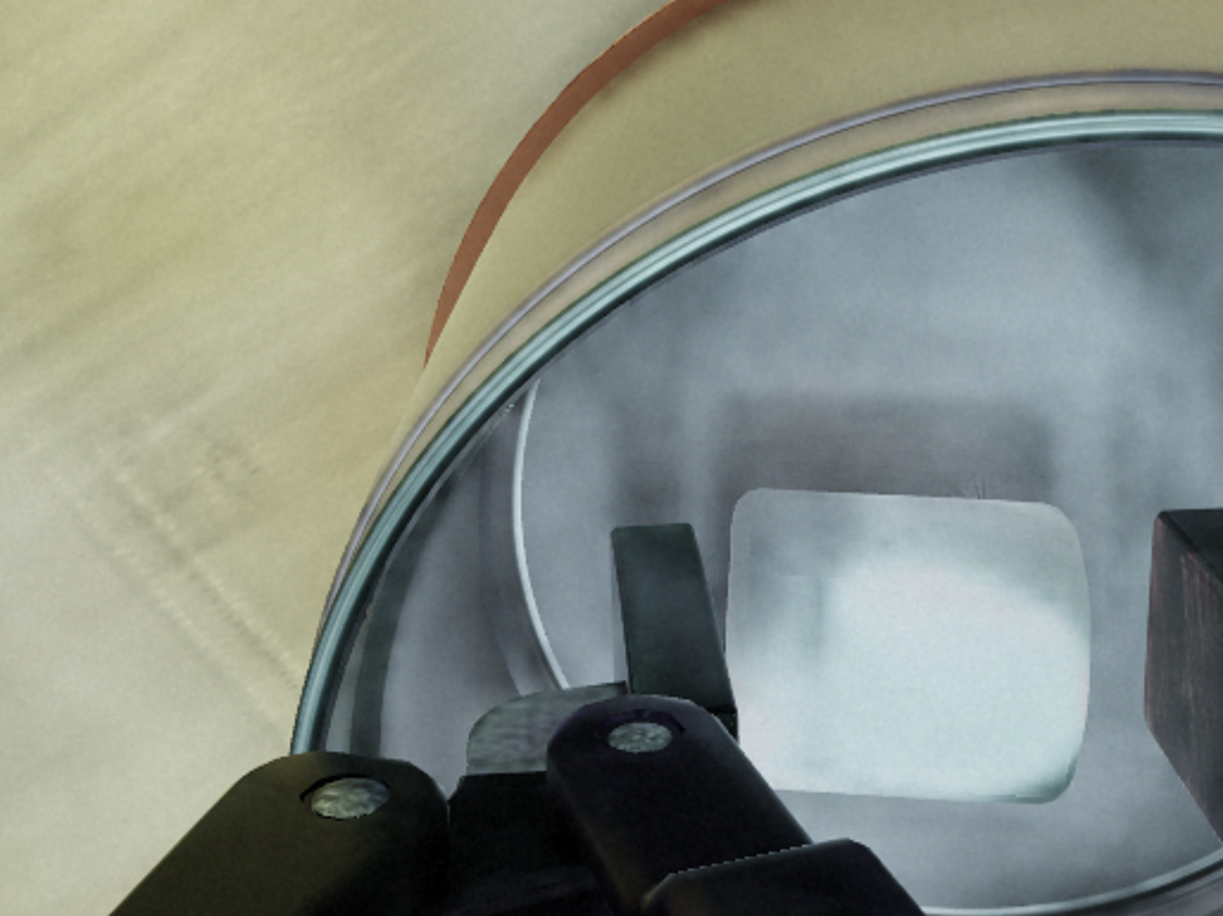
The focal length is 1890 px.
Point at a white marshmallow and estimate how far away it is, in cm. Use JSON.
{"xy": [883, 676], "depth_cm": 16.5}
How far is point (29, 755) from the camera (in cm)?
23.3
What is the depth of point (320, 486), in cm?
21.8
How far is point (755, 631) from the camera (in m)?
0.166
